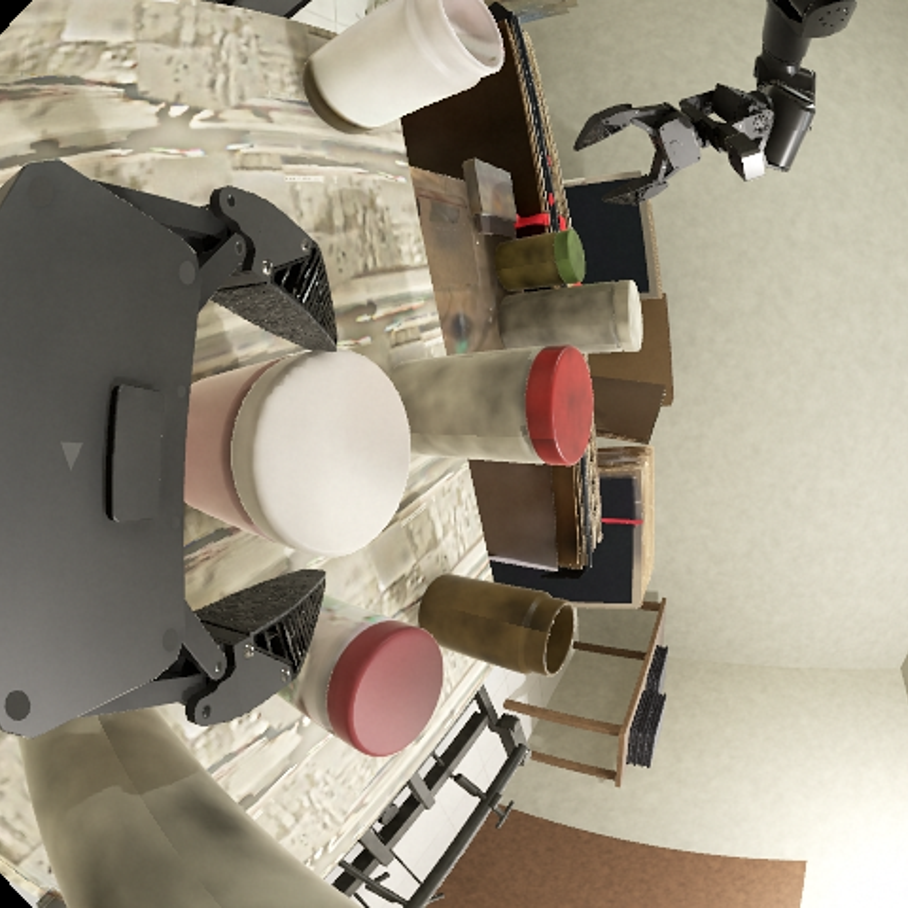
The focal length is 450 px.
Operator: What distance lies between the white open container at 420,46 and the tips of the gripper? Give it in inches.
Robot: 11.6
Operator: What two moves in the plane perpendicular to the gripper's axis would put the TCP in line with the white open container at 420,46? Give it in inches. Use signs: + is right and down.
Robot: 0.7, -11.5
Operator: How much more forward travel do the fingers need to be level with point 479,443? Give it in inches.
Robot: 6.3
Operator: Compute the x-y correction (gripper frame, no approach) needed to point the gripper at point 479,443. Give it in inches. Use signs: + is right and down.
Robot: 1.8, -0.7
